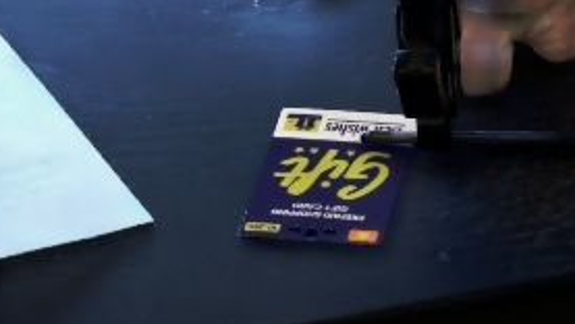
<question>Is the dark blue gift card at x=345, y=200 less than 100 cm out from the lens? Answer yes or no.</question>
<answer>No</answer>
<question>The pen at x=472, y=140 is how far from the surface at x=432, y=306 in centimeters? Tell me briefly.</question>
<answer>roughly 15 cm</answer>
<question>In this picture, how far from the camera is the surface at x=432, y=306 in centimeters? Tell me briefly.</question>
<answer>Close to 308 cm.</answer>
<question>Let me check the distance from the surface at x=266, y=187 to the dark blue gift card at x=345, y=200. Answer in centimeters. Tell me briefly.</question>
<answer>Roughly 5 cm.</answer>
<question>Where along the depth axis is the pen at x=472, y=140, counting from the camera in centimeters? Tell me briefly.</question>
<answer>Roughly 319 cm.</answer>
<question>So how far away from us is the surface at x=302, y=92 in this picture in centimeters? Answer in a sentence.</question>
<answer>The surface at x=302, y=92 sits about 326 cm away.</answer>
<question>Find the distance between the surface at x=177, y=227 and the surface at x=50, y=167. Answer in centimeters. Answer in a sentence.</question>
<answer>The distance is about 10 cm.</answer>
